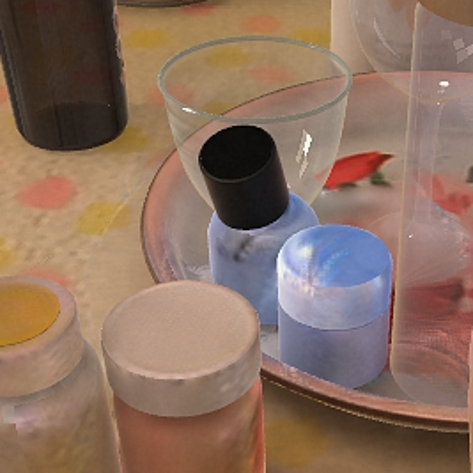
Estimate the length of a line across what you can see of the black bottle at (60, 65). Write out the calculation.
Real size ≈ 6.8 cm
Edge pixels: (3, 73), (121, 58)
Size in the image = sqrt((121 - 3)^2 + (73 - 58)^2) = 119 px
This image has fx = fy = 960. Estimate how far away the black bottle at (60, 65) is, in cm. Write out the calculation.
Depth = focal length * real size / size in the image = 960 * 6.8 / 119 = 54.9 cm
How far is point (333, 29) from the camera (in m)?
0.661
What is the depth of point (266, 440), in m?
0.406
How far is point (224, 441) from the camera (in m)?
0.324
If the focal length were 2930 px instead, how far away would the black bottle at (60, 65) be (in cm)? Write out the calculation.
Depth = focal length * real size / size in the image = 2930 * 6.8 / 119 = 167.4 cm
